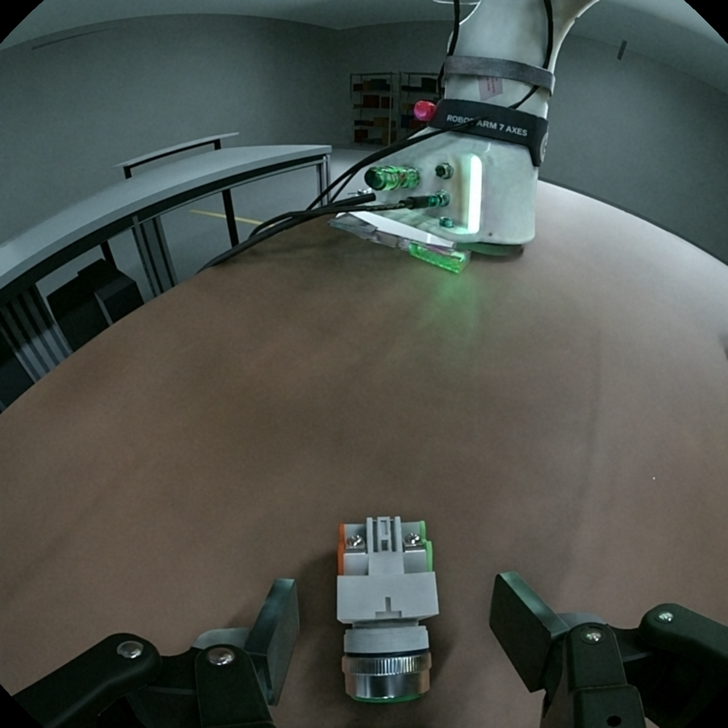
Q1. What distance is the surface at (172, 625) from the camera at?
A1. About 0.092 meters.

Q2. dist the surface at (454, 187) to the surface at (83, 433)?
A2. About 0.371 meters.

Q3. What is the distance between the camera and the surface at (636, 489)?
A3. About 0.135 meters.

